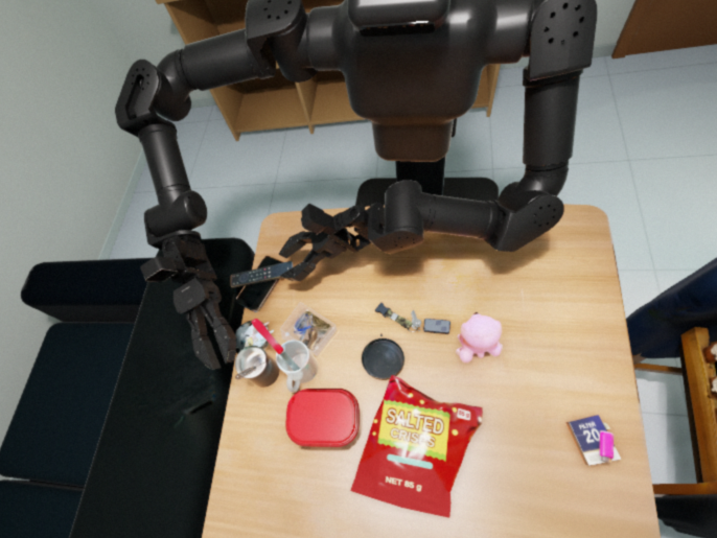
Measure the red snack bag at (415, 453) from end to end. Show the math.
True size ≈ 22.4 cm
Edge pixels: (398, 506), (434, 400)
Size in the image = √((434 - 398)² + (506 - 400)²) = 112 px
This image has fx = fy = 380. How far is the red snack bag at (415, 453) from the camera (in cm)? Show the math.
Distance = focal length × true size / size in the image = 380 × 22.4 / 112 = 76.0 cm
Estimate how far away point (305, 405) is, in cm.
83.8
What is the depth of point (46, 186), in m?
1.92
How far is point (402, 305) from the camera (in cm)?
95.1
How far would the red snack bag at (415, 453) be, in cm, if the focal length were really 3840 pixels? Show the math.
Distance = focal length × true size / size in the image = 3840 × 22.4 / 112 = 768.0 cm
